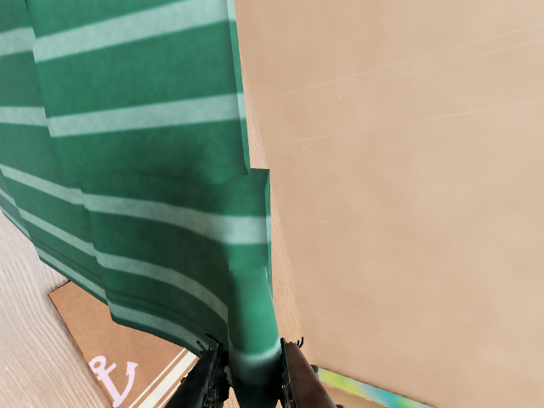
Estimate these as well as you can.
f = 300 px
sensor-to-point at (343, 81) distance (centimeters) = 52
nearer item, the long thin multicolored strip located at (403, 403) vs the point at (168, 99) = point at (168, 99)
the point at (212, 58) range from camera (centimeters) = 8
